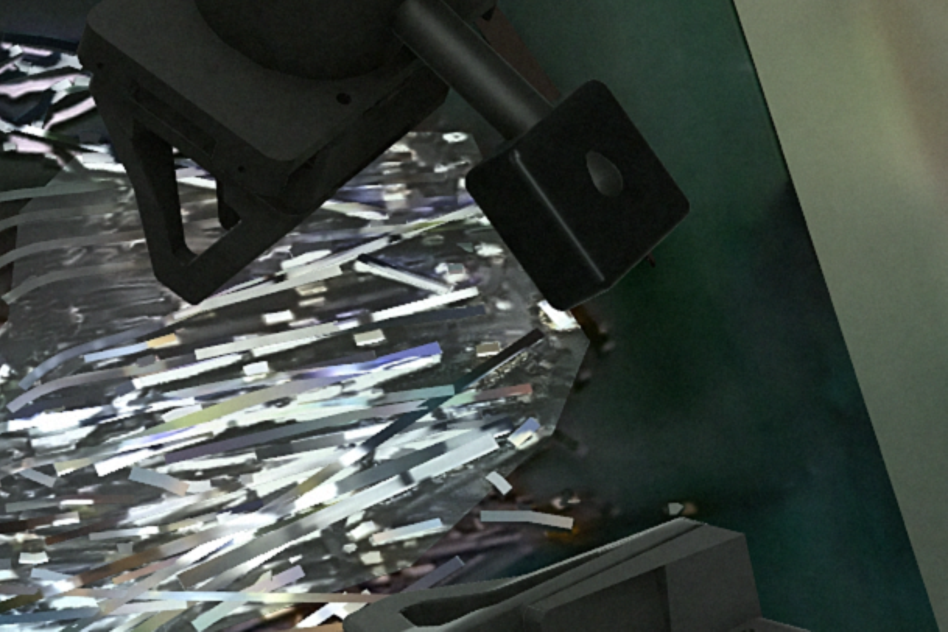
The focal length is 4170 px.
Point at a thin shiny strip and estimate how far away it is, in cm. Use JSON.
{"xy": [83, 413], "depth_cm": 117.8}
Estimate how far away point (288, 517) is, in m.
1.157
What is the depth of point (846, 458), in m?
1.162
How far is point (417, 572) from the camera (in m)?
1.147
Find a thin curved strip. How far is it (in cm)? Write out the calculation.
Position in the image: (31, 379)
Opposite edges: (20, 381), (170, 314)
Size in pixels = √((170 - 20)² + (381 - 314)²) = 164 px
Physical size ≈ 4.8 cm
Distance from the camera = focal length × physical size / size in pixels = 4170 × 4.8 / 164 = 122.0 cm
